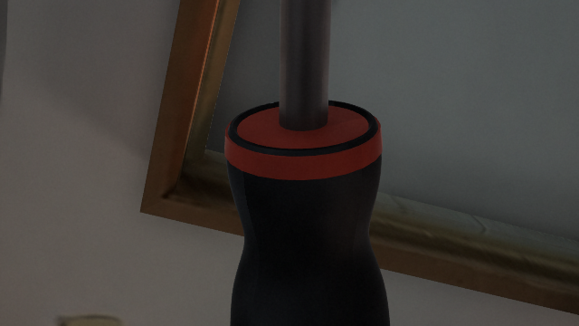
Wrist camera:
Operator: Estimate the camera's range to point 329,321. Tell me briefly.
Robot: That's 8.3 centimetres.
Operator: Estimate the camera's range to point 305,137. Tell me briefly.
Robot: That's 7.9 centimetres.
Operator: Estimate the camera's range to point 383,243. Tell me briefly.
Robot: That's 16.6 centimetres.
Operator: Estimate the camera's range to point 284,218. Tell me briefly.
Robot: That's 7.8 centimetres.
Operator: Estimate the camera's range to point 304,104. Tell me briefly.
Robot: That's 7.9 centimetres.
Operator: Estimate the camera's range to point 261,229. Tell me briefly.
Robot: That's 8.1 centimetres.
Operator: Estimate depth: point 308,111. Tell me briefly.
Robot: Looks like 7.9 centimetres.
